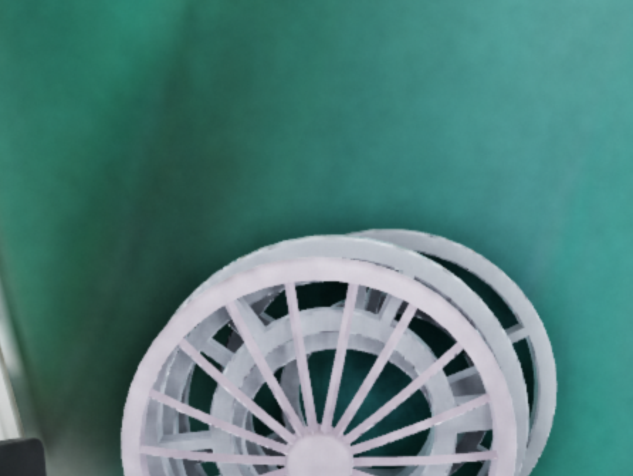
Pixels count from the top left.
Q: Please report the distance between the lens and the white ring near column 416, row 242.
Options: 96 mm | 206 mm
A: 96 mm
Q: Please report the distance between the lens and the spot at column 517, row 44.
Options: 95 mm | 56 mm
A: 95 mm
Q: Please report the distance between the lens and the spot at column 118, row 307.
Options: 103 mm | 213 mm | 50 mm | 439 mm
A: 103 mm
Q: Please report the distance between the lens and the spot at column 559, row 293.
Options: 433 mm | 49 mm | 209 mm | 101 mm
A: 101 mm
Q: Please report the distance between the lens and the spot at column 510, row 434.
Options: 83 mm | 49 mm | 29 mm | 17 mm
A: 83 mm
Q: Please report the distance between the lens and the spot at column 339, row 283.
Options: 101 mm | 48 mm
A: 101 mm
